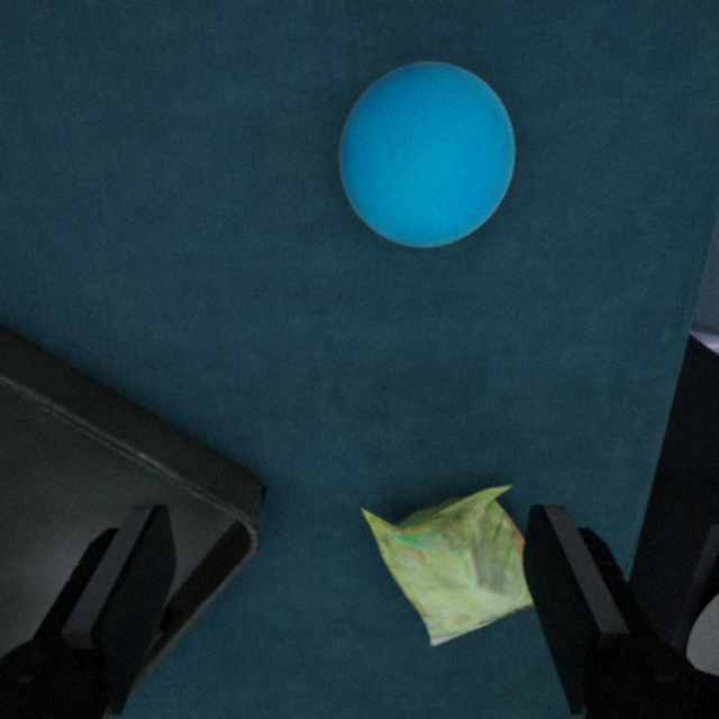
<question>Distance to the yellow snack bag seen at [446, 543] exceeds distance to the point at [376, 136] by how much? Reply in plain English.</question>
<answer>Depth difference is 0.100 m.</answer>
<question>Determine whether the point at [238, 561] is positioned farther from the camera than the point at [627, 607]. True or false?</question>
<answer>true</answer>
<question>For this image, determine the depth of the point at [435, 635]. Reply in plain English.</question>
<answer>I'd say 0.340 m.</answer>
